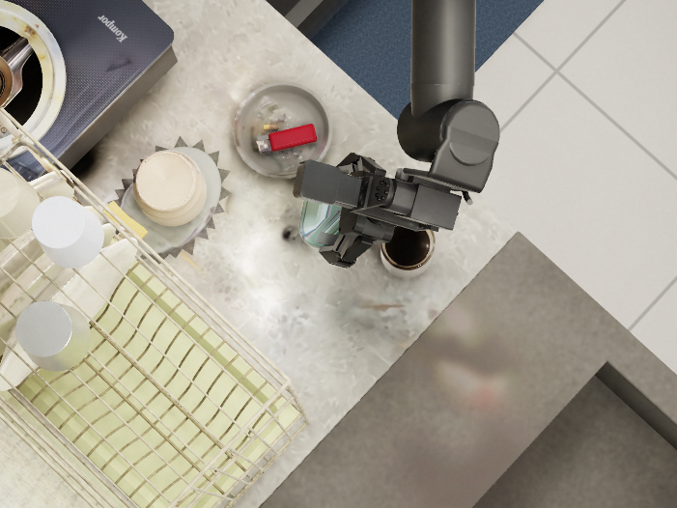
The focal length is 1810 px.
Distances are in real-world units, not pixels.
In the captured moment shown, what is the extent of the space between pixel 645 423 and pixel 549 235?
72.4cm

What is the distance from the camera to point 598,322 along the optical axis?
235.8 cm

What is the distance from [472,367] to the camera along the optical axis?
2351 millimetres

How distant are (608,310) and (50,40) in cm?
126.8

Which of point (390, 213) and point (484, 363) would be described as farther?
point (484, 363)

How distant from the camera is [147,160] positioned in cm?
230.8

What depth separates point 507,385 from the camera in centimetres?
234.7

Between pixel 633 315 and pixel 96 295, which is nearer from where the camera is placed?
pixel 96 295

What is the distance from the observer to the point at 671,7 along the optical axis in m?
3.22

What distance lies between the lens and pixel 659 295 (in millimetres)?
3143

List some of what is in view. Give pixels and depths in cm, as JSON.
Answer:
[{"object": "steel cup", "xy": [51, 350], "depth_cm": 183.3}, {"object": "wire dish rack", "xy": [4, 117], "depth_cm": 185.6}, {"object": "pale blue cup", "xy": [75, 234], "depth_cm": 184.1}, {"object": "cream container", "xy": [177, 195], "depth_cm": 230.3}, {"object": "pale cream cup", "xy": [17, 201], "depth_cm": 185.5}, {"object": "round ashtray", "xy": [273, 105], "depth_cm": 240.3}]

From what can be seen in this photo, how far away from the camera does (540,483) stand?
2482mm

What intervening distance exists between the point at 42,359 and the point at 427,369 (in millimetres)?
657

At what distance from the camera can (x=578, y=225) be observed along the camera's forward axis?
3165 millimetres

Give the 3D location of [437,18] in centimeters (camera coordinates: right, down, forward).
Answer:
(11.3, -27.1, 208.7)

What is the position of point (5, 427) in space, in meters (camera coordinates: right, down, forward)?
(-0.334, 0.174, 1.815)

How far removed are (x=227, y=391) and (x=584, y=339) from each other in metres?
0.48

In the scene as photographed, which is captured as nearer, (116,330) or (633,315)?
(116,330)
